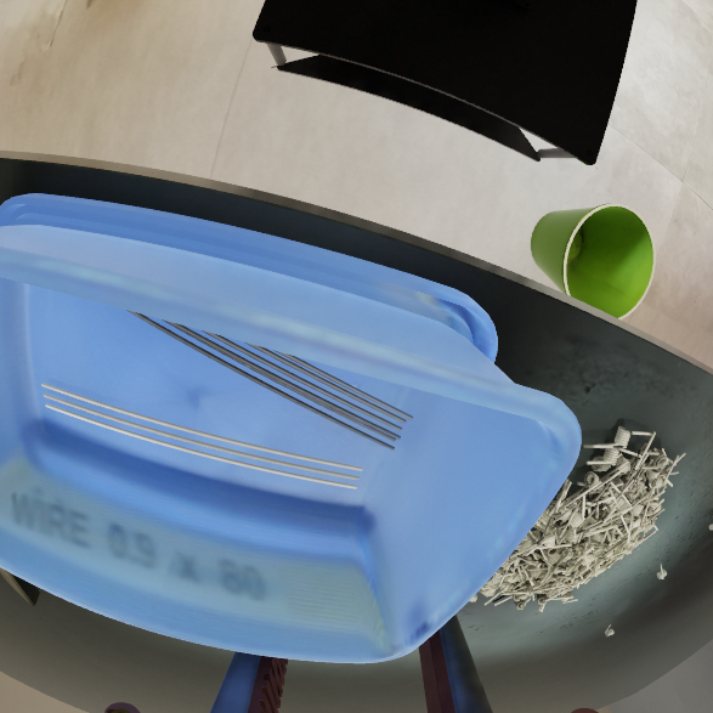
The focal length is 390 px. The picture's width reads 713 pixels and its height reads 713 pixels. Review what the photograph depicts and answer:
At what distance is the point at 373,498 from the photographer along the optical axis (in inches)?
3.72

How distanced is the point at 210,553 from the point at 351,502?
0.122 feet

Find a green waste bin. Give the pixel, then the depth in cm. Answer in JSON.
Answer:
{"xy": [611, 250], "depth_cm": 79.8}

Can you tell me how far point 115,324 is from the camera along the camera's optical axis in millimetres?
71

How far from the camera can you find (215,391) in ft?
0.258

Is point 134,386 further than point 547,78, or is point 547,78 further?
point 547,78

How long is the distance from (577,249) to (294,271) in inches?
41.11

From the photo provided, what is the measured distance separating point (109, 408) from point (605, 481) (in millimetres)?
136

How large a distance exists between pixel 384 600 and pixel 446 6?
0.661 m

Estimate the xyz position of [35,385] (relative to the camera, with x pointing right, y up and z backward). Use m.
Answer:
(-0.080, -0.007, -0.075)

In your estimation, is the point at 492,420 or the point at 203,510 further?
the point at 203,510

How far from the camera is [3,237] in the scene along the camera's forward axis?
41 millimetres

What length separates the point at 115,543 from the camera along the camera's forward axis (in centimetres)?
7.1

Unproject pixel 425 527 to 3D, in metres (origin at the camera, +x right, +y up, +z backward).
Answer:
(0.014, -0.035, -0.074)

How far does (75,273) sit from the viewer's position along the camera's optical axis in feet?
0.098

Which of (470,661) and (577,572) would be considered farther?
(577,572)

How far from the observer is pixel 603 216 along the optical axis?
74.6 cm

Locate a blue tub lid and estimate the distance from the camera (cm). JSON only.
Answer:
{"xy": [391, 288], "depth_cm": 7.3}

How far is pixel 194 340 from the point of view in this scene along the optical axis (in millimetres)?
73
